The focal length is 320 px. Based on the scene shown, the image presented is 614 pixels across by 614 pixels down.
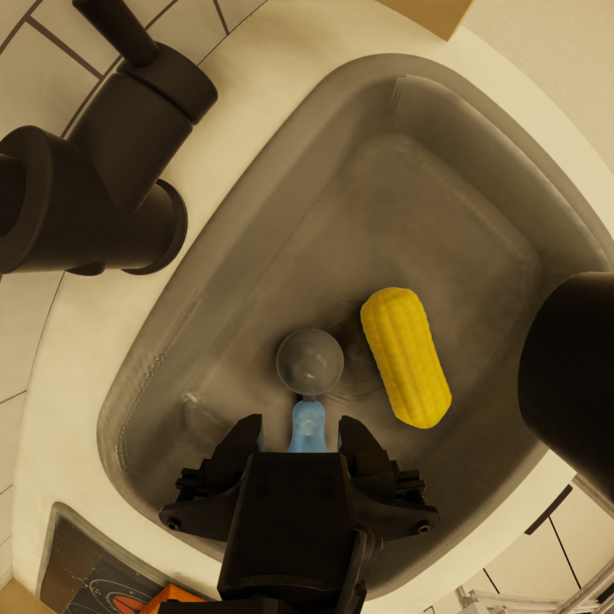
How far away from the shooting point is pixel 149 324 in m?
0.104

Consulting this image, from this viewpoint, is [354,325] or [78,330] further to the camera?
[354,325]

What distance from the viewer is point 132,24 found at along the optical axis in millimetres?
37

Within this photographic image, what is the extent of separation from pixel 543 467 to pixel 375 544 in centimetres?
12.8

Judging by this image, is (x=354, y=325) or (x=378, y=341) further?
(x=354, y=325)

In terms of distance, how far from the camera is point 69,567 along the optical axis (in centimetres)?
13.0

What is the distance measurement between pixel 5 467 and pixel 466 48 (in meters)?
0.331

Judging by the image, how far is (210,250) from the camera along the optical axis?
100mm

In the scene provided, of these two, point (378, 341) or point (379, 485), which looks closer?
point (379, 485)

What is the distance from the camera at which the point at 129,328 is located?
0.360ft

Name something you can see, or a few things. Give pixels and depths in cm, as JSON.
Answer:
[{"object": "yellow corn", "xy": [386, 324], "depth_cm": 14.0}]

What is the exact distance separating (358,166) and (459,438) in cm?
16.2

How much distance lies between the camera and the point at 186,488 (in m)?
0.105

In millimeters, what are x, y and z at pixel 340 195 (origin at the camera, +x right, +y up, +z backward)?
(18, 60, -163)

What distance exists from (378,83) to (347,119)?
0.064 feet

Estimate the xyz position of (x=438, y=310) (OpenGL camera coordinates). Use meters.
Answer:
(0.074, -0.002, -0.170)

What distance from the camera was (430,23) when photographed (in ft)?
0.286

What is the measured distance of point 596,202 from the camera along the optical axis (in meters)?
0.099
